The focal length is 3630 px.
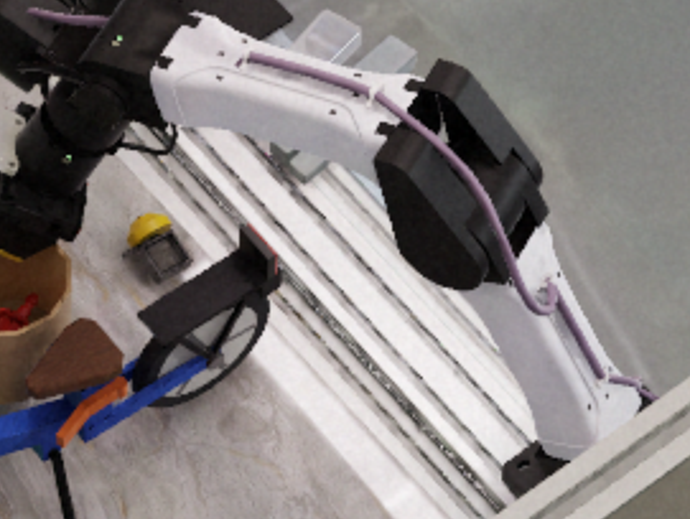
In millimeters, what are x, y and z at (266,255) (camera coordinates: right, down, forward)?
(-56, -3, 2581)

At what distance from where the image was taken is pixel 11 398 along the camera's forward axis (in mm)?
2601

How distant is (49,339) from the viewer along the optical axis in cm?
256.9

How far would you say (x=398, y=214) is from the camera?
7.666 feet

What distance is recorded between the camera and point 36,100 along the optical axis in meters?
2.83

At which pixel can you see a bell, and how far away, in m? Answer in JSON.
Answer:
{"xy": [151, 237], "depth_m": 2.744}

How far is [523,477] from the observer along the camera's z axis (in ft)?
8.70

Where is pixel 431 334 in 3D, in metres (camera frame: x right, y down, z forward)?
(0.065, 0.057, 2.735)

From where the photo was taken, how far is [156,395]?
2.63m

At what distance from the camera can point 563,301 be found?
2.41 m

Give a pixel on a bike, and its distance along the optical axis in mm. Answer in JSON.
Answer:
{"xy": [179, 362], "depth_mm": 2632}

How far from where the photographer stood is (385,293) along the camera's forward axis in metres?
2.76

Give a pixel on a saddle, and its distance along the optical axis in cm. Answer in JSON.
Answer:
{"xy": [67, 359], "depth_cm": 253.3}

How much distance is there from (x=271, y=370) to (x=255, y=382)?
16 millimetres
